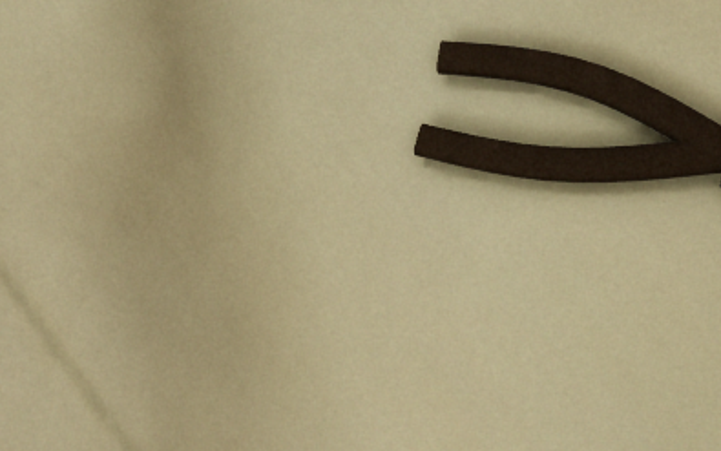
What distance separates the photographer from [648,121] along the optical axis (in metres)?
0.371

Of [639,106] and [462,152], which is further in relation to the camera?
[462,152]

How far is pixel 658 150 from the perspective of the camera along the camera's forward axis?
1.207 ft

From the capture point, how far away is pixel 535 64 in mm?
391

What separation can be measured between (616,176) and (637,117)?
31 millimetres

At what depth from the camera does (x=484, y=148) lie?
396 millimetres

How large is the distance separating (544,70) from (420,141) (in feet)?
0.242

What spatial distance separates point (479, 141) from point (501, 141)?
0.44 inches

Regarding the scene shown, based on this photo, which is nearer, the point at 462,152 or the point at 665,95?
the point at 665,95

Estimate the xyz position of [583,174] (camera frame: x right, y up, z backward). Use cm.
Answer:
(11.1, 2.6, -37.9)

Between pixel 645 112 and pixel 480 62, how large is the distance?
3.42 inches

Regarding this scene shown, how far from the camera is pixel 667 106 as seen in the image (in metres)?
0.368

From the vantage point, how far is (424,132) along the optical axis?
40.8 cm

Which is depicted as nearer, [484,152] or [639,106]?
[639,106]

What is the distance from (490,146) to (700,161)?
10.1 centimetres

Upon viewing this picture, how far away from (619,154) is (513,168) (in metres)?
0.052

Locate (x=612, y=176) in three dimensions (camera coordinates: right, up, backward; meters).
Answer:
(0.124, 0.024, -0.374)

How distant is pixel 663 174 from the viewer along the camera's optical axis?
1.203ft

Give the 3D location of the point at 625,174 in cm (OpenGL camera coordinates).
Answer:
(12.9, 2.5, -37.2)

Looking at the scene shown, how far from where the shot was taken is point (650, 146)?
37.0 cm

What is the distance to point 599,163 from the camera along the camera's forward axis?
1.234ft
